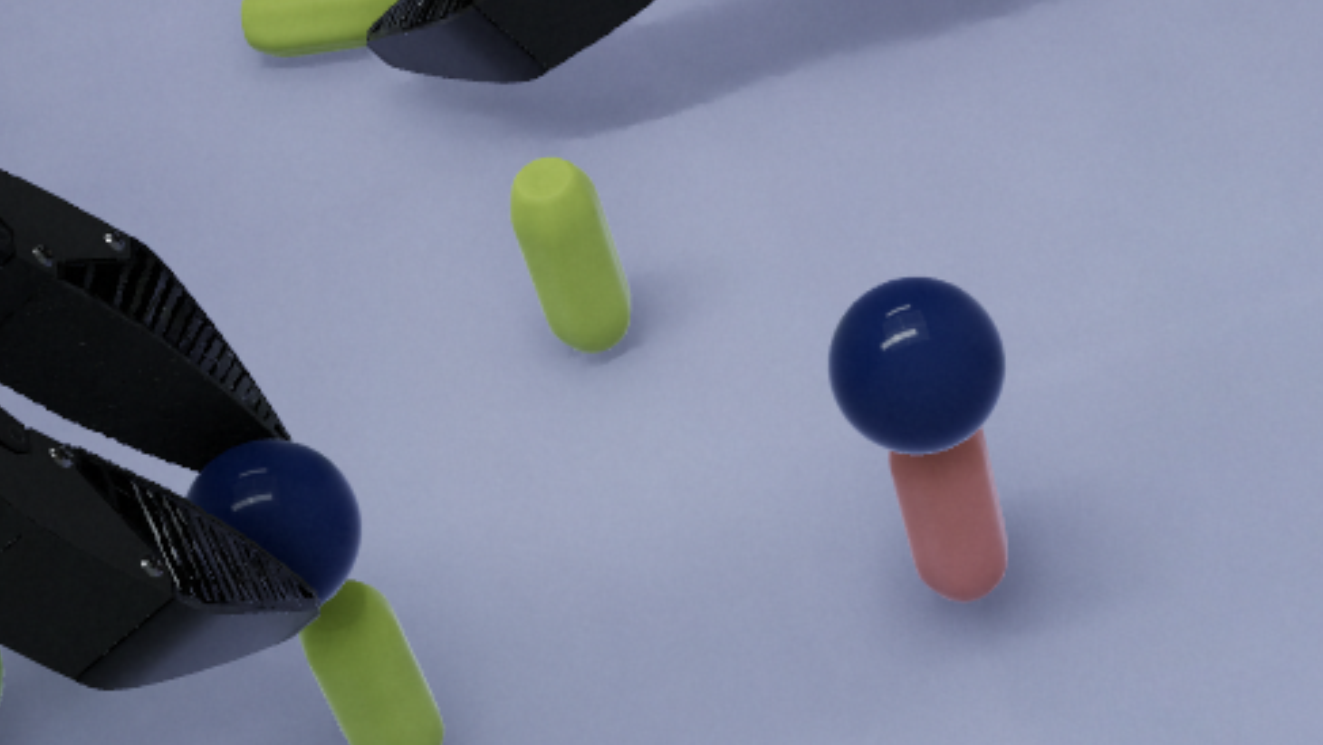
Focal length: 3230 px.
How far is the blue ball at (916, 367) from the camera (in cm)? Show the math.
Actual size: about 3.4 cm
Edges: (916, 278), (916, 453)
Size in pixels = 453 - 278 = 175 px
Depth = focal length * actual size / size in pixels = 3230 * 3.4 / 175 = 62.8 cm
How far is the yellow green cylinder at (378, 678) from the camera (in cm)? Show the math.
Actual size: about 1.9 cm
Edges: (329, 703), (415, 660)
Size in pixels = sqrt((415 - 329)^2 + (703 - 660)^2) = 96 px
Depth = focal length * actual size / size in pixels = 3230 * 1.9 / 96 = 63.9 cm
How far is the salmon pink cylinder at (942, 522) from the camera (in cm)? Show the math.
Actual size: about 2.0 cm
Edges: (904, 532), (1001, 508)
Size in pixels = sqrt((1001 - 904)^2 + (532 - 508)^2) = 100 px
Depth = focal length * actual size / size in pixels = 3230 * 2.0 / 100 = 64.6 cm
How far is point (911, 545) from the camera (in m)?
0.665
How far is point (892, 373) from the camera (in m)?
0.615
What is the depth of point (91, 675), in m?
0.567
